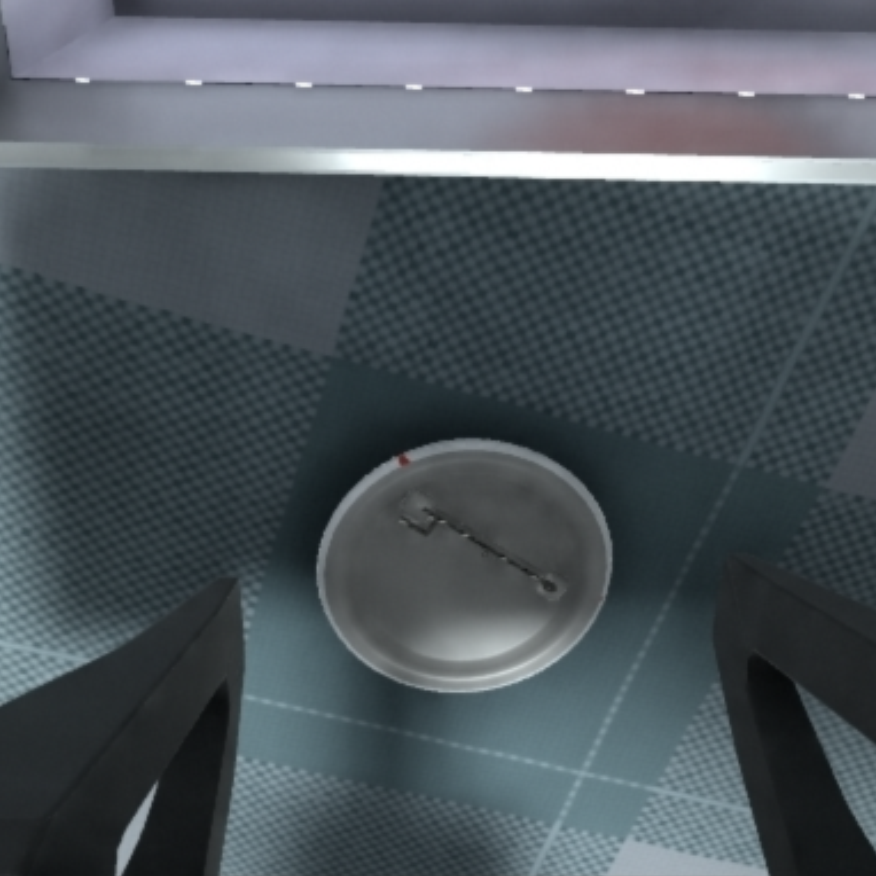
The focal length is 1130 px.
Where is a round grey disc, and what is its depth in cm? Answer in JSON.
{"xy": [452, 549], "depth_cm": 16.4}
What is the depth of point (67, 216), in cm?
14.4
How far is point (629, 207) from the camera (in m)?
0.143
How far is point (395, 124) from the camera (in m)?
0.083
